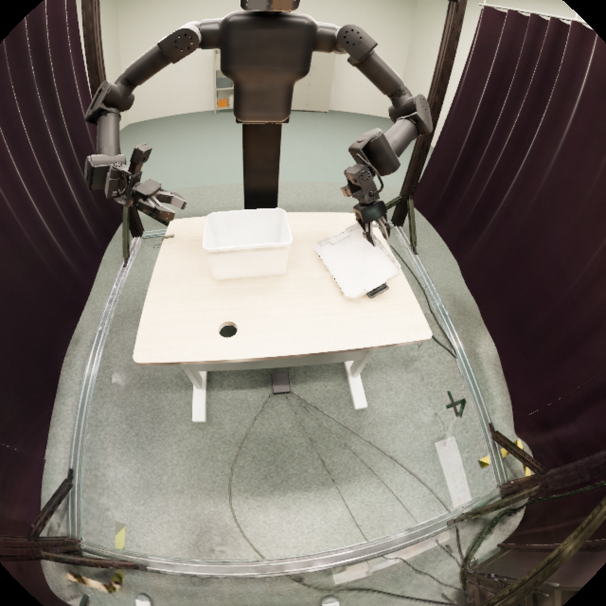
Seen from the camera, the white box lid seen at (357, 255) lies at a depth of 82.6 centimeters.
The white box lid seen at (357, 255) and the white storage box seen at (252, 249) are 32.8 centimeters apart.
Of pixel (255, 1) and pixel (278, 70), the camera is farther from pixel (278, 70).
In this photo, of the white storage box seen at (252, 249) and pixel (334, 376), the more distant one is pixel (334, 376).
